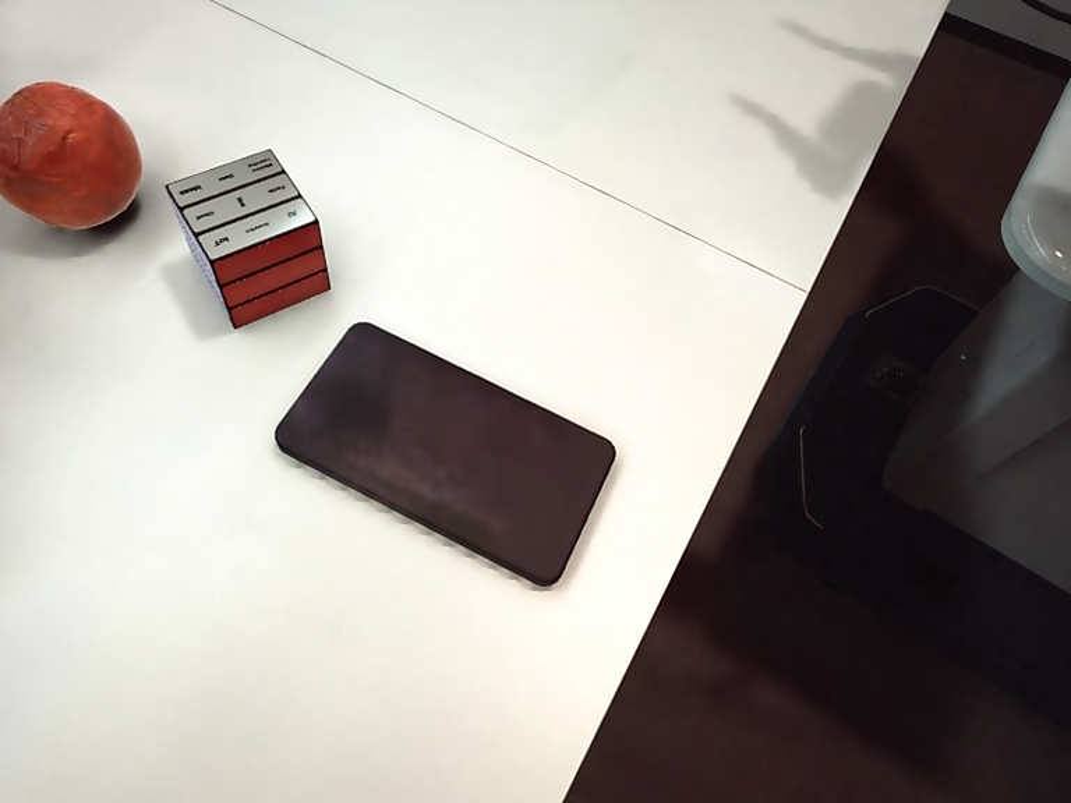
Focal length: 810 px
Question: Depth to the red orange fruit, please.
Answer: Somewhere near 42 cm.

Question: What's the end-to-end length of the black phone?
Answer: It's 16 cm long.

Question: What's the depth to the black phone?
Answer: About 41 cm.

